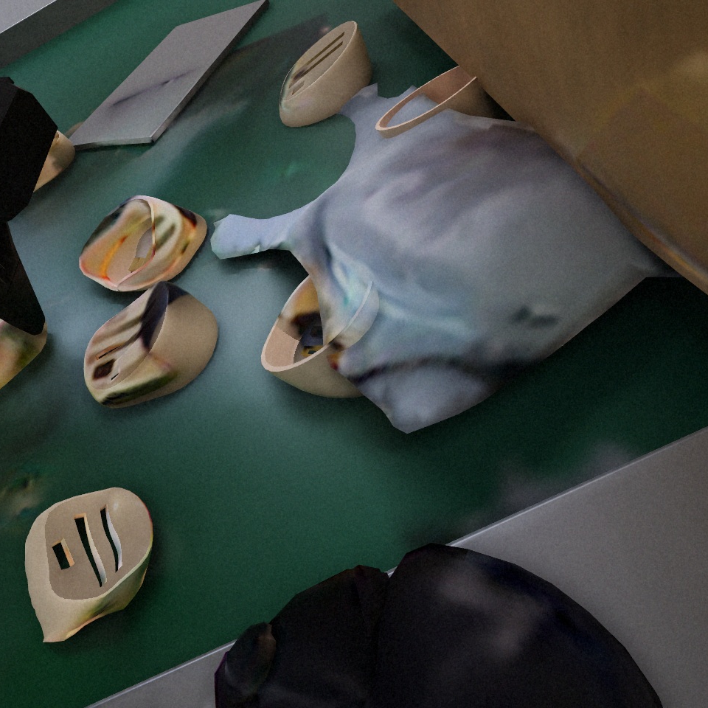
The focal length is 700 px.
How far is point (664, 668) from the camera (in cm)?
14.1
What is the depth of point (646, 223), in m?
0.20
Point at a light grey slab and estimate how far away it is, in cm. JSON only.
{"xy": [144, 98], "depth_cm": 48.2}
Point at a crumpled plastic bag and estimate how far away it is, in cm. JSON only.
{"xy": [447, 253], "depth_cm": 21.7}
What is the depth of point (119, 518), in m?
0.25
